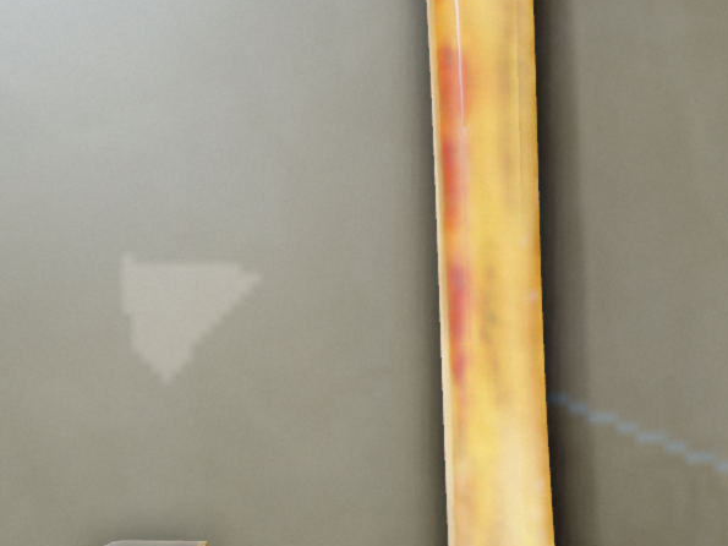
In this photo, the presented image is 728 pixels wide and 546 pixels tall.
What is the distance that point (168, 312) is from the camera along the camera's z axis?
0.11 meters

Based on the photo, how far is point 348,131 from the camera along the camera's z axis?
0.368ft

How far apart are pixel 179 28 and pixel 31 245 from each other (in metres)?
0.02

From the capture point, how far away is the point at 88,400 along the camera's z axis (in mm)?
109

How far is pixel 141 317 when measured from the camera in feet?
0.36

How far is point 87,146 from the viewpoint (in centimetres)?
11.4

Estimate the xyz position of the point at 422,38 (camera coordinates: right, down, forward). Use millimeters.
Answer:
(5, -20, 113)

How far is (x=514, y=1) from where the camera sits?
0.10 metres

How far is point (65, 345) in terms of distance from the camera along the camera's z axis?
0.362ft

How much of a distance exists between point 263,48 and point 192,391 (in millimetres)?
30

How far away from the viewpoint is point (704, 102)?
0.361 ft

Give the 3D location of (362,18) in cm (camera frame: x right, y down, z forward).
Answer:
(0.0, -2.2, 11.4)

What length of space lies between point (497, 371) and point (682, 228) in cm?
2.2

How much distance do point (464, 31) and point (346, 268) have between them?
0.84 inches

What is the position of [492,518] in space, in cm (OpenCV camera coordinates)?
(0.9, 1.7, 9.4)

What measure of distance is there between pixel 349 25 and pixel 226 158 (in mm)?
16

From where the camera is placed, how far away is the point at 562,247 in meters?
0.11
